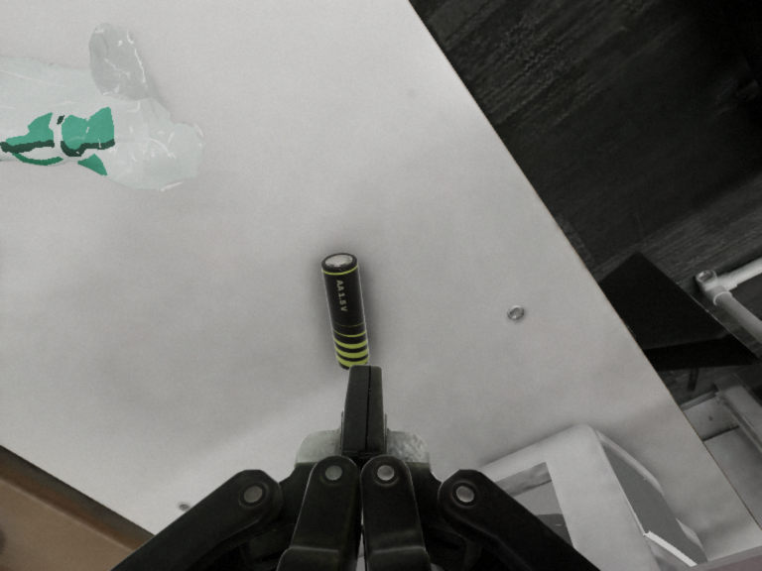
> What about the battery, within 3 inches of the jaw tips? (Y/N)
Y
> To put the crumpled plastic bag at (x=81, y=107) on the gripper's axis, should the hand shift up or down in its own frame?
up
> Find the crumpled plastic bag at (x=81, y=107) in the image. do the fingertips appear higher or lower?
lower
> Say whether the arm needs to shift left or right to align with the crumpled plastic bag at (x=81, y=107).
left
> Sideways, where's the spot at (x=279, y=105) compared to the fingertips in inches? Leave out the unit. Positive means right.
-1.2
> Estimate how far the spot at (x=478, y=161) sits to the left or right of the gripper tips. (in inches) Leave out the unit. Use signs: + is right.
1.6
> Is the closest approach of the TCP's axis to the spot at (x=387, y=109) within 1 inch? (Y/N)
N
